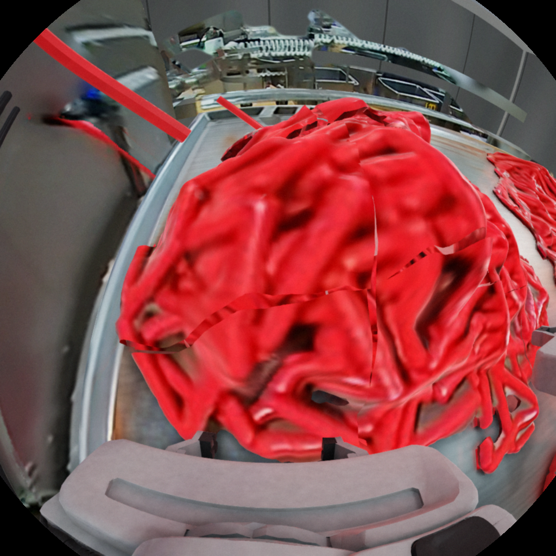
Input: What's the distance to the surface at (x=446, y=271) from the camera position?
Output: 10.0cm.
Input: If I'm looking through this camera, how far away is the surface at (x=202, y=393)?
Output: 15.5cm.
Input: Could you estimate how far the surface at (x=432, y=198) is from the camera?
Output: 9.3cm.
